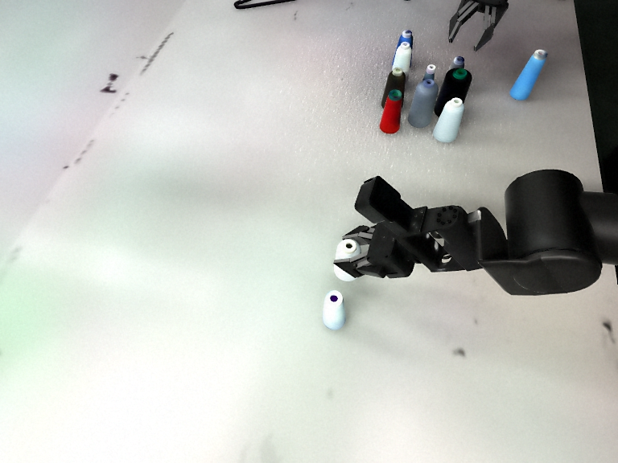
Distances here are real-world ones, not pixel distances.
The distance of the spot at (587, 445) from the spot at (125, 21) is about 157.8cm.
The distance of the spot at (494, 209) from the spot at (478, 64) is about 46.7cm.
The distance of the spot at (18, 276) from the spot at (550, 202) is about 94.3cm.
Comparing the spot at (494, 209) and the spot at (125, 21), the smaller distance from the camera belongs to the spot at (494, 209).
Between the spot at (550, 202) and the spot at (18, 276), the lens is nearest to the spot at (550, 202).
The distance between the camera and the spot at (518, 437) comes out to 56.7cm.
